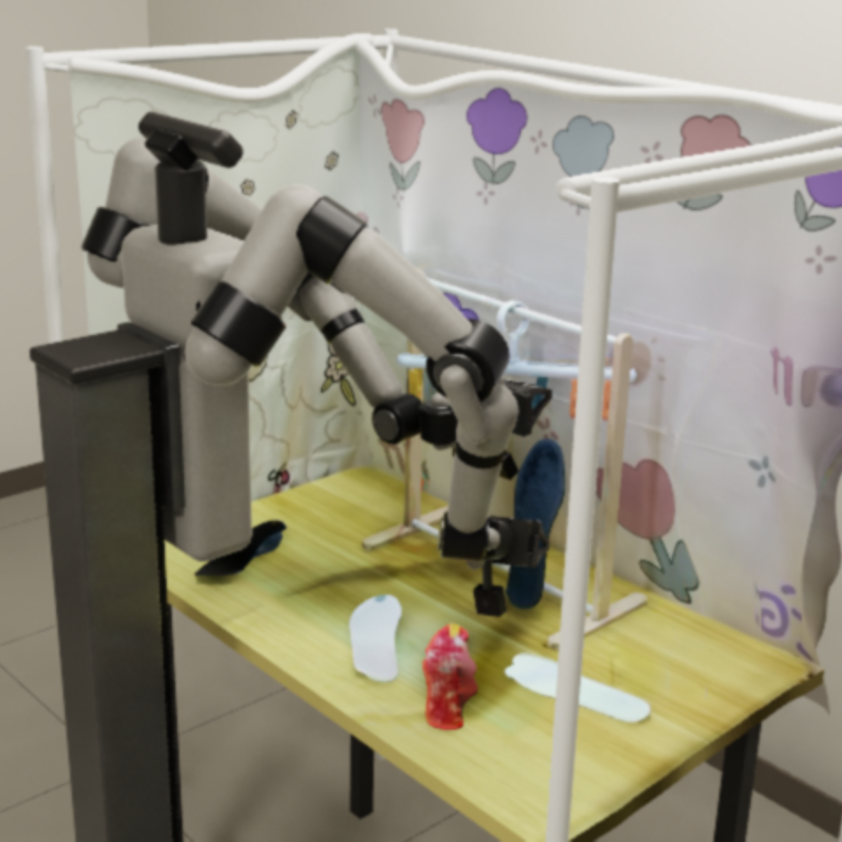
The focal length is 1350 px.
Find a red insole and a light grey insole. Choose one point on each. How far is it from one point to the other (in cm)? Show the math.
Red insole: at (449, 688), depth ≈ 185.0 cm
Light grey insole: at (367, 658), depth ≈ 191.2 cm
Gap in the image plane ≈ 12.2 cm
Depth gap = 191.2 - 185.0 = 6.2 cm
Straight-line distance = √(gap in the image plane² + depth gap²) = √(12.2² + 6.2²) = 13.7 cm
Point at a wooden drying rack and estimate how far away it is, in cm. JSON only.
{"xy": [621, 369], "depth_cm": 189.3}
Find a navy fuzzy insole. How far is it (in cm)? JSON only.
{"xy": [542, 486], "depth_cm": 203.2}
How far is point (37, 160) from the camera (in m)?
1.996
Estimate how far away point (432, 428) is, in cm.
193.2
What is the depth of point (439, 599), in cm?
209.9
